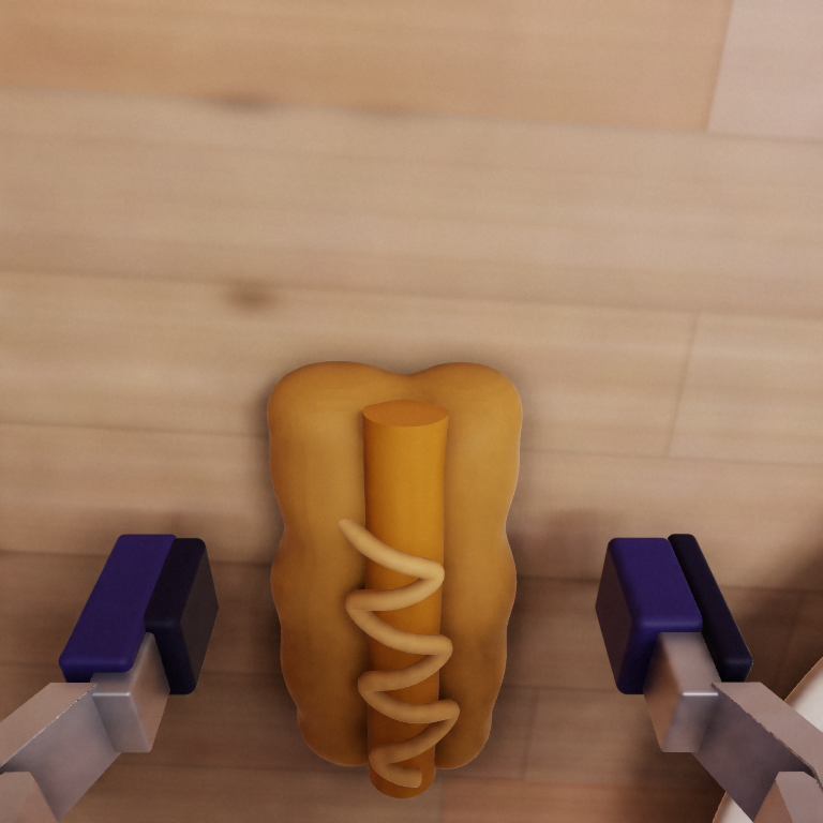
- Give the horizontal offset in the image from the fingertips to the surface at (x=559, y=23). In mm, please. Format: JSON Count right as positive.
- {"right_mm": 27}
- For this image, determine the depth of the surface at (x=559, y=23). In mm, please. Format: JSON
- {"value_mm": 125}
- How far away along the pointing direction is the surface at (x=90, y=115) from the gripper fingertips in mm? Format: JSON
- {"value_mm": 35}
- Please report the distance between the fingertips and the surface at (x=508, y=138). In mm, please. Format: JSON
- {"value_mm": 86}
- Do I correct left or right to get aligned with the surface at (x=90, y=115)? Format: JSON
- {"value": "left"}
